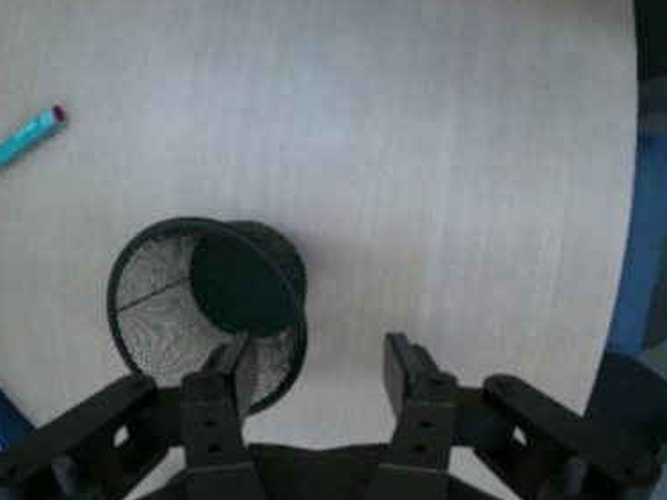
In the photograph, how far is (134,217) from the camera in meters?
0.260

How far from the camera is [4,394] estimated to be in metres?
0.302

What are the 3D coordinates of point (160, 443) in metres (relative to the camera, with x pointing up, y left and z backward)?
(-0.056, 0.048, -0.100)

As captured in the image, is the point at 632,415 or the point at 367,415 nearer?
the point at 367,415

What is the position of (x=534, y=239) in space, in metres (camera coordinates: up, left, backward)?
(0.004, -0.133, -0.248)

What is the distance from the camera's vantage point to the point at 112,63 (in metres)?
0.241

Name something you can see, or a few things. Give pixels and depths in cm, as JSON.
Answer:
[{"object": "black mesh pen holder", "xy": [239, 292], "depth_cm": 26.2}]

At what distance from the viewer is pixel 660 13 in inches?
9.51

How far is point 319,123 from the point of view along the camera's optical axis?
0.242m

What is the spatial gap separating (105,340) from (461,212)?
0.278 m

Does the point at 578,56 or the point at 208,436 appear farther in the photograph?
the point at 578,56

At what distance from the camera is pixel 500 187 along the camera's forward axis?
24.3 centimetres

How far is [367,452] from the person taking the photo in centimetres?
8.0

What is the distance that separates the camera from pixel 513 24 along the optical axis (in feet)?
0.729

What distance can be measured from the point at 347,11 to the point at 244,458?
0.819ft

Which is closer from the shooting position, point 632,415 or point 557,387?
point 557,387

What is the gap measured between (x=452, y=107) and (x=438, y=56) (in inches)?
1.38

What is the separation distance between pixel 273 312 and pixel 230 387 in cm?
14.8
